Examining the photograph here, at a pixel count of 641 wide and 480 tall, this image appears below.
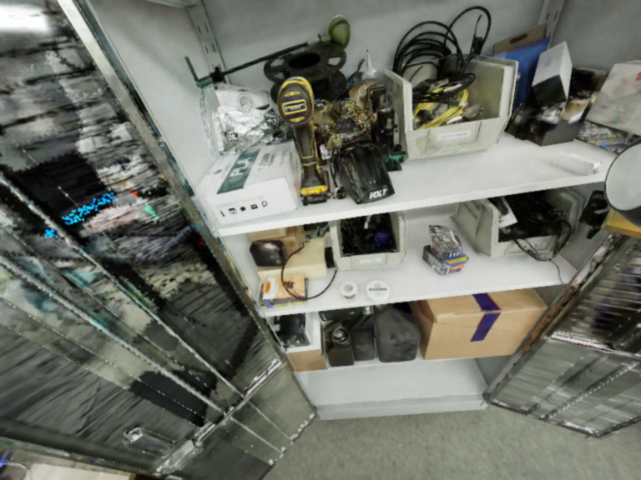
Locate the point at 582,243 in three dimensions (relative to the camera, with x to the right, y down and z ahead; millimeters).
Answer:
(686, 10, 631)

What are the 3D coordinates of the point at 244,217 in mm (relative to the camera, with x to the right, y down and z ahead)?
(-158, -46, 503)

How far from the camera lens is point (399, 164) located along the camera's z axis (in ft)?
1.83

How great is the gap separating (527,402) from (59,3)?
67.32 inches

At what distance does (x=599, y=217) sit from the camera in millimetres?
417

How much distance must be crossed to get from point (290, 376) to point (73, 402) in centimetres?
59.8

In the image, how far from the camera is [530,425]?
1.21 meters

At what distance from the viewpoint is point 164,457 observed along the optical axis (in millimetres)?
612

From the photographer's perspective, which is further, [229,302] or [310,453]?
[310,453]

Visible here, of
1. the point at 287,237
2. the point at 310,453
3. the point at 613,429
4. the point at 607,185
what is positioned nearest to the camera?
the point at 607,185

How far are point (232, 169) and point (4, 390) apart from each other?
50.5cm

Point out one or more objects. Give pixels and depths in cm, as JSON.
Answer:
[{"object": "clear plastic bag", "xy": [230, 138], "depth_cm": 57.4}, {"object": "grey bin", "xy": [368, 262], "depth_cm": 71.8}, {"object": "box", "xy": [552, 72], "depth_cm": 50.5}]

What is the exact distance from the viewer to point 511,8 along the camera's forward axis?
24.03 inches

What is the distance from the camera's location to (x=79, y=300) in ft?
1.23

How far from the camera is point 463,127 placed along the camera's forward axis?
1.669 feet

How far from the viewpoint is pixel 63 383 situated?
0.41 meters

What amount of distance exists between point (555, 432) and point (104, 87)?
201.2cm

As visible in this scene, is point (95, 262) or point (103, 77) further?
point (95, 262)
